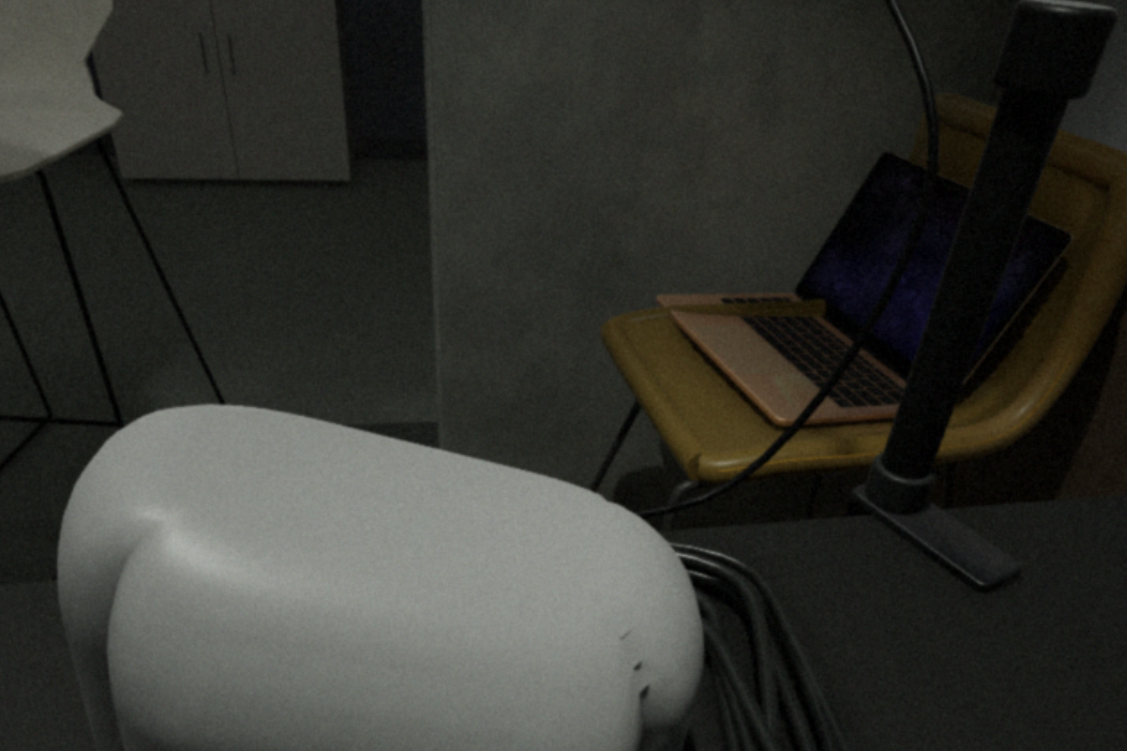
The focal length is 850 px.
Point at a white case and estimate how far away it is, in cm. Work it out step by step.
Pixel: (236, 587)
Opposite edges: (60, 607), (686, 732)
Size in pixels = sqrt((686 - 60)^2 + (732 - 607)^2) = 638 px
True size: about 14.6 cm
Depth = focal length * true size / size in pixels = 850 * 14.6 / 638 = 19.5 cm
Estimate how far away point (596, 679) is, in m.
0.19
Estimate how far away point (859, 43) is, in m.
1.08
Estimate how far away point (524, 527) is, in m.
0.21
